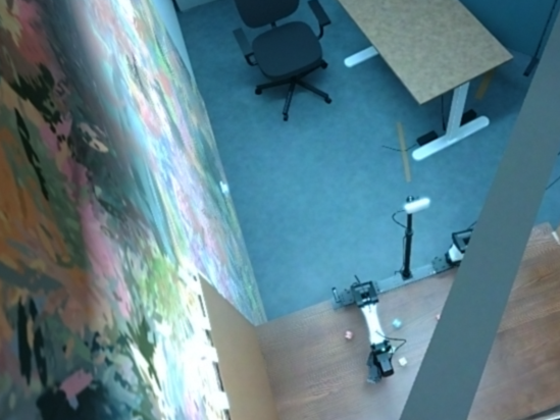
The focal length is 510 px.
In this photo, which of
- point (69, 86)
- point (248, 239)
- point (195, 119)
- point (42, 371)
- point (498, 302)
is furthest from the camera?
point (248, 239)

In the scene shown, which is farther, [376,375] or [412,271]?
[412,271]

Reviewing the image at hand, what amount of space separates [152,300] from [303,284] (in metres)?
2.158

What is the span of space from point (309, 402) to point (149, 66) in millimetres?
1749

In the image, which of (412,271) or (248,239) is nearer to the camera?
(412,271)

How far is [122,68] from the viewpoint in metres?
1.912

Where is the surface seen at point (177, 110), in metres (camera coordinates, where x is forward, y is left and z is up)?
(2.810, 0.550, 0.542)

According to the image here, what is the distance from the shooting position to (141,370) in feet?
3.706

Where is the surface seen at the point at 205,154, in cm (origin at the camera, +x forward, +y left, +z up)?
(326.7, 46.6, 35.3)

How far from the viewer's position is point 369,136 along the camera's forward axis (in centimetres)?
383.7

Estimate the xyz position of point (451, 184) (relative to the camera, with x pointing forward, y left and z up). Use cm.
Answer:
(354.6, -122.2, 18.5)

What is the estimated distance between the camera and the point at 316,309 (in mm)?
2607

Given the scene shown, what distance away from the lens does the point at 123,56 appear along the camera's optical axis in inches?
78.63

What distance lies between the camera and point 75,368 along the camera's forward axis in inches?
34.50

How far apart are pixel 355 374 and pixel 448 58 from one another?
200.6 centimetres

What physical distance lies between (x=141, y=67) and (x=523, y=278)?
6.779ft

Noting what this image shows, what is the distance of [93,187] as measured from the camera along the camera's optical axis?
1.226m

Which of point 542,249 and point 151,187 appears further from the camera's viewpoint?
point 542,249

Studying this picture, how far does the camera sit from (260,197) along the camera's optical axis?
12.413ft

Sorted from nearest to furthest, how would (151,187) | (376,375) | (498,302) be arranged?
(498,302), (151,187), (376,375)

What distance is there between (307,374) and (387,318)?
18.60 inches

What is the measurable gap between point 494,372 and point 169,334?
164.2 centimetres

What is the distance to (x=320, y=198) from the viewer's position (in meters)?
3.689
